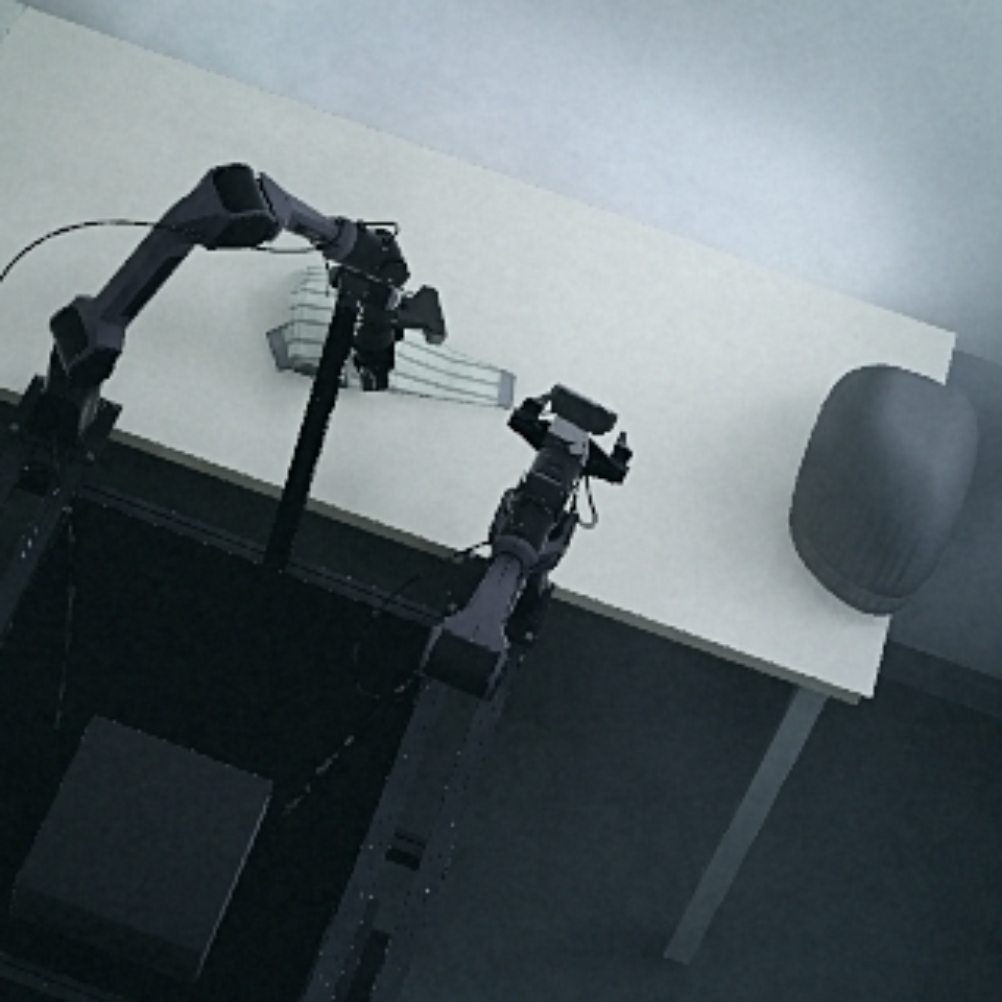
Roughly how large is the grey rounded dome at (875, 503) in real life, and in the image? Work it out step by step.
Physical size ≈ 31.7 cm
Endpoints: (843, 600), (919, 372)
Apparent size = √((919 - 843)² + (600 - 372)²) = 240 px
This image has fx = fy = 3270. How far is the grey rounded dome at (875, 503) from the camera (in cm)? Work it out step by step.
Depth = focal length × physical size / apparent size = 3270 × 31.7 / 240 = 431.9 cm
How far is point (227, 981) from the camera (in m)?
3.783
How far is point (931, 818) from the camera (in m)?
5.091
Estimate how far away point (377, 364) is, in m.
4.271
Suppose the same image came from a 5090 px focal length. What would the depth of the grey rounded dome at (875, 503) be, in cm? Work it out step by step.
Depth = focal length × physical size / apparent size = 5090 × 31.7 / 240 = 672.3 cm
